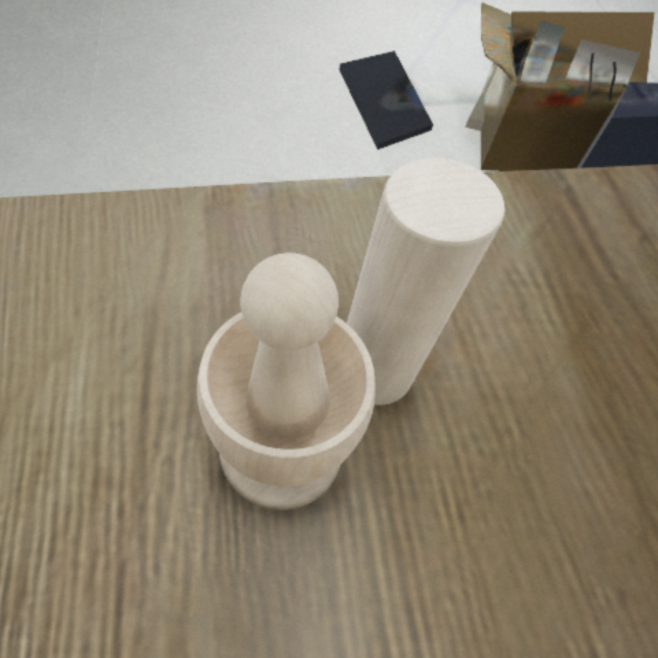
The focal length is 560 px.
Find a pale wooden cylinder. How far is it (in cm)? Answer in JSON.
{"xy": [394, 314], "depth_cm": 15.5}
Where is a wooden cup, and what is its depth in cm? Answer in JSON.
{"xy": [309, 476], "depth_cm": 14.4}
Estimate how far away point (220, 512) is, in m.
0.182
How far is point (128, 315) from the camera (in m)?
0.223
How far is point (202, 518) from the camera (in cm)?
18.1
